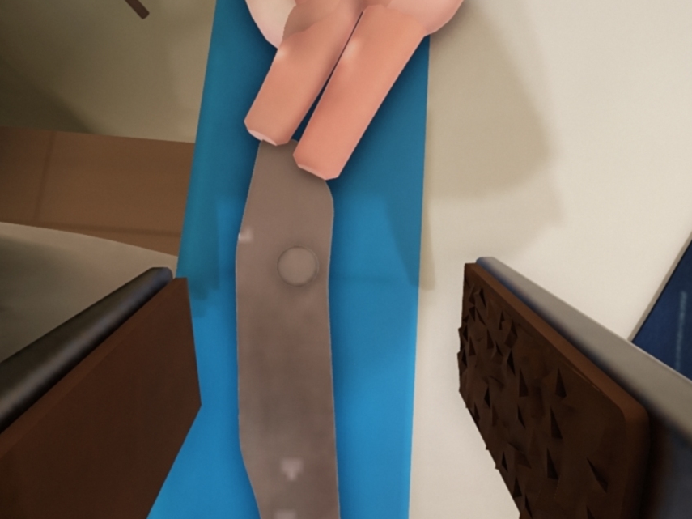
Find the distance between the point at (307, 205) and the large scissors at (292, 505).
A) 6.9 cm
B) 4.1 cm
A
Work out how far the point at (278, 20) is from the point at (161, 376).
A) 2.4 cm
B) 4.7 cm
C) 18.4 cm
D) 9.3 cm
D
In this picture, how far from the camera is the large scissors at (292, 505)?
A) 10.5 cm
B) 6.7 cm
A
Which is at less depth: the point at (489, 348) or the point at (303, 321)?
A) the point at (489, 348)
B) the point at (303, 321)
A
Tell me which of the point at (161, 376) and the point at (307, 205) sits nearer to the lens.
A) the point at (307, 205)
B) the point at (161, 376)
B
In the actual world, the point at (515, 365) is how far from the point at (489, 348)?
0.9 cm.
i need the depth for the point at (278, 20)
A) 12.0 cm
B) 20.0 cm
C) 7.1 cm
A
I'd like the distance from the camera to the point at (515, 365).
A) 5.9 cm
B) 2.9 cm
A
